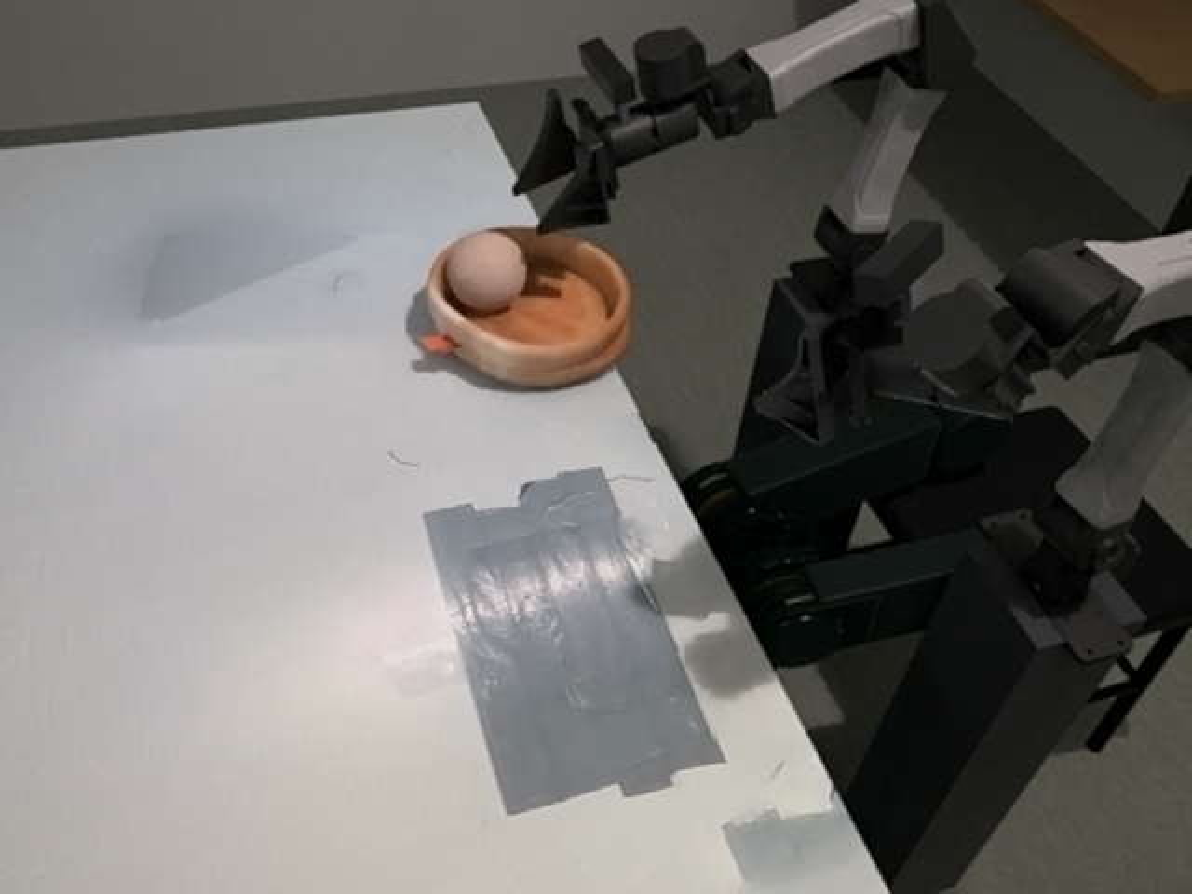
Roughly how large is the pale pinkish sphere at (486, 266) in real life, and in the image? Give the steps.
Physical size ≈ 8.5 cm
Opposite edges: (486, 233), (486, 311)
Size in the image = 311 - 233 = 78 px
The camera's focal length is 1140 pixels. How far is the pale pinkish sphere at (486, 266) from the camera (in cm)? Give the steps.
Depth = focal length · physical size / size in the image = 1140 · 8.5 / 78 = 124.2 cm
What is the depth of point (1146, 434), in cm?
104.0
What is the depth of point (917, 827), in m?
1.493
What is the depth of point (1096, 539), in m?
1.118
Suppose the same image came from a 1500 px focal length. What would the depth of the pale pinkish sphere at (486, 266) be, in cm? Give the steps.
Depth = focal length · physical size / size in the image = 1500 · 8.5 / 78 = 163.5 cm
